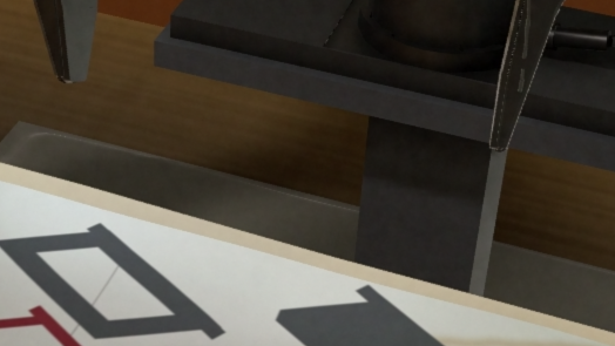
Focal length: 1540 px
Between the point at (9, 192) and the point at (59, 46), the more distant from the lens is the point at (9, 192).
Between the point at (170, 291) and the point at (301, 81), the more distant from the lens is the point at (301, 81).
Between the point at (373, 161) and the point at (24, 323), the more distant from the lens is the point at (373, 161).
The depth at the point at (579, 129) is 23.0 inches.
